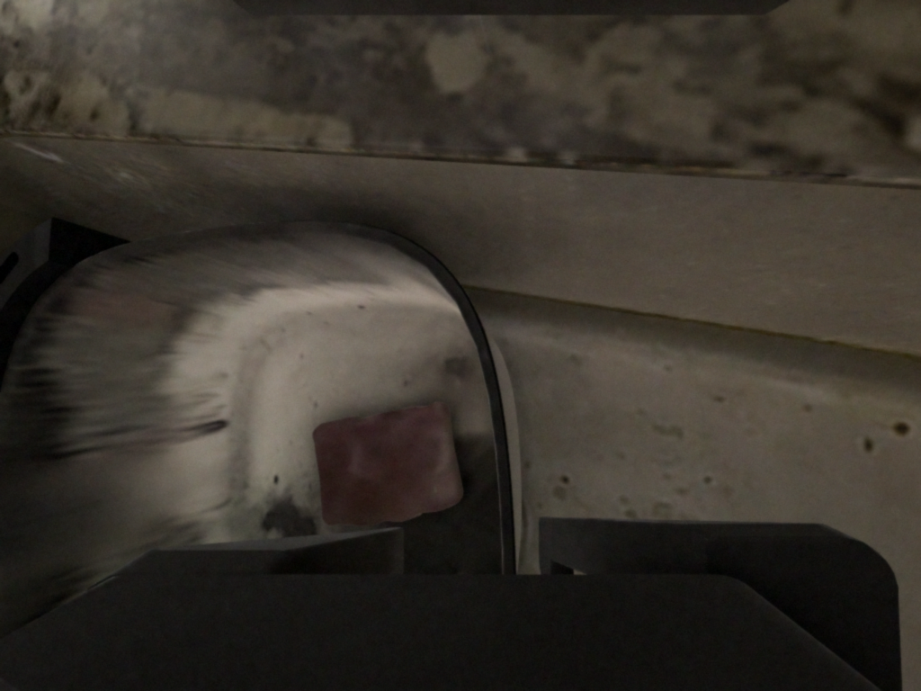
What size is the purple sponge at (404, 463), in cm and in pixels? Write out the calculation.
True span: about 9.1 cm
Opposite edges: (319, 477), (455, 455)
Span in pixels = sqrt((455 - 319)^2 + (477 - 455)^2) = 138 px
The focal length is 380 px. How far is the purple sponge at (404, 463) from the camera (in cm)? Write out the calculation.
Distance = focal length * true span / span in pixels = 380 * 9.1 / 138 = 25.1 cm
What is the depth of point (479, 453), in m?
0.24
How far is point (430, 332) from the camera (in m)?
0.26
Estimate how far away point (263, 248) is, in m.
0.16
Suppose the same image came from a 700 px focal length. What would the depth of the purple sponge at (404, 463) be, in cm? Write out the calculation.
Distance = focal length * true span / span in pixels = 700 * 9.1 / 138 = 46.2 cm
